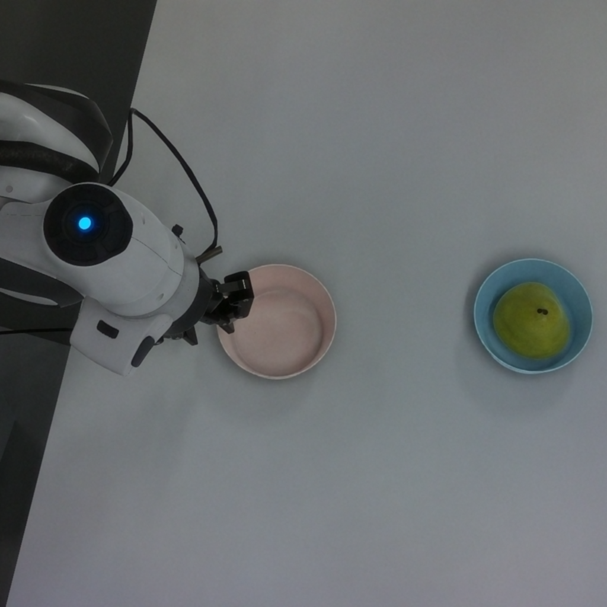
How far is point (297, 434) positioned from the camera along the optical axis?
1.935m

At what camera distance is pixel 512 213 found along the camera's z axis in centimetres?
200.9

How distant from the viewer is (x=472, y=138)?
2035 mm

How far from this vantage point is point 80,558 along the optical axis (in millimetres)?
1895

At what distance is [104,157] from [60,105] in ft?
0.215

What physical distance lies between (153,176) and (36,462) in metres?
0.782

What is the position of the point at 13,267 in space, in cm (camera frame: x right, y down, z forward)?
(-24.0, -3.0, 160.8)

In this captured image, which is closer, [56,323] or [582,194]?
[582,194]

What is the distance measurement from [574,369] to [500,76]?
32.9cm

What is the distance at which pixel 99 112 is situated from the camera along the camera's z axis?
166.2cm

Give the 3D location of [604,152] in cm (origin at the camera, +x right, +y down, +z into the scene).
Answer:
(31.6, -15.9, 203.1)

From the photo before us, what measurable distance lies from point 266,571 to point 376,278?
1.055ft

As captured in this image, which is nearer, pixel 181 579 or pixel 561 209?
pixel 181 579

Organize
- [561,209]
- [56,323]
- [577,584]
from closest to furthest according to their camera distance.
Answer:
[577,584] < [561,209] < [56,323]

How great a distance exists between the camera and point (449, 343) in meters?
1.965

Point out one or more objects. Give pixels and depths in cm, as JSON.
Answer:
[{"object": "green pear", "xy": [517, 316], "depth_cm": 189.8}]

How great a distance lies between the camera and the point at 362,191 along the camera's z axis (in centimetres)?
201.6

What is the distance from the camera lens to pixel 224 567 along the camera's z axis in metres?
1.893
